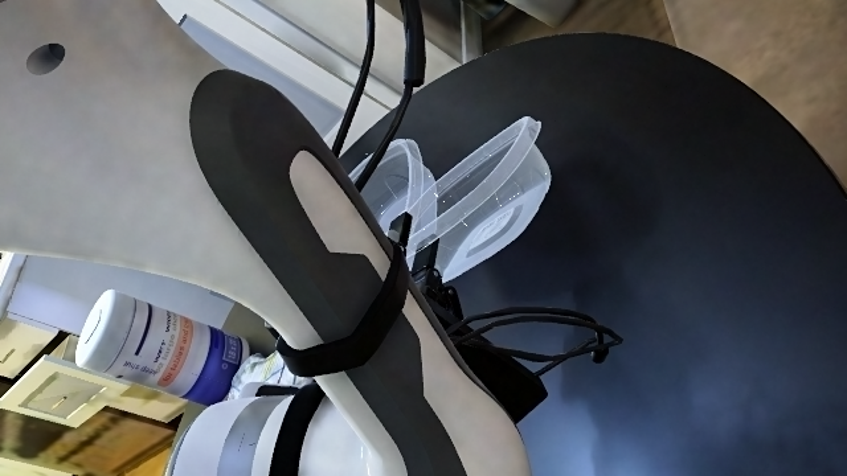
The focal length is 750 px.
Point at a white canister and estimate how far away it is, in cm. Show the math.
Pixel: (163, 333)
Endpoints: (164, 392), (191, 318)
Span in pixels = sqrt((191 - 164)^2 + (392 - 318)^2) = 79 px
Physical span: about 10.6 cm
Depth = focal length * physical span / span in pixels = 750 * 10.6 / 79 = 100.6 cm
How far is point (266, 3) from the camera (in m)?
2.206
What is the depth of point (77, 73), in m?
0.223
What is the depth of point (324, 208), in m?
0.267
